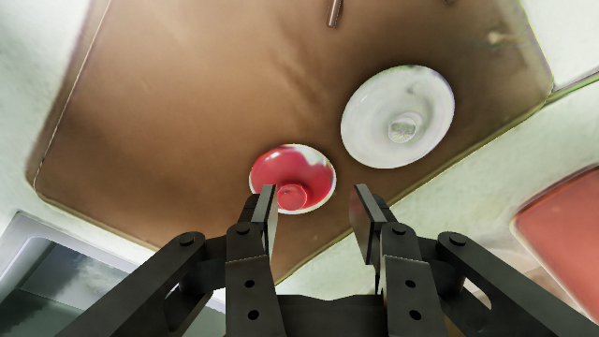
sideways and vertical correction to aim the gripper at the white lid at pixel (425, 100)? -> right: 0.085 meters, then up: 0.043 meters
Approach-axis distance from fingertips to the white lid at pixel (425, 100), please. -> 0.076 meters
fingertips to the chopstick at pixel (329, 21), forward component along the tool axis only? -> 0.068 meters
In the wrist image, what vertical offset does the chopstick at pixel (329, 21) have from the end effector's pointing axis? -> up: 0.094 meters
